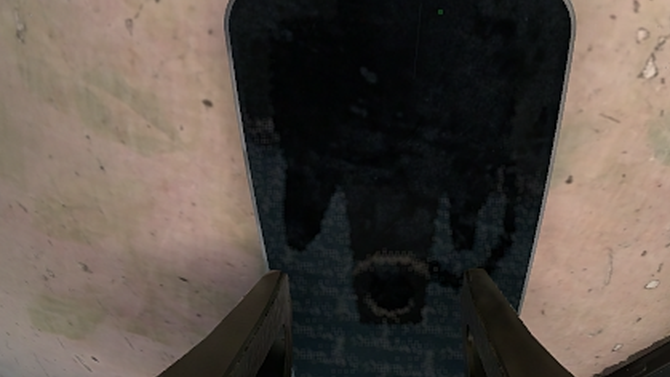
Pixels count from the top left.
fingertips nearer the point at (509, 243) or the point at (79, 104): The point at (509, 243).
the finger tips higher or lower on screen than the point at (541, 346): Higher.
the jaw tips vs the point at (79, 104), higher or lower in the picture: Lower.
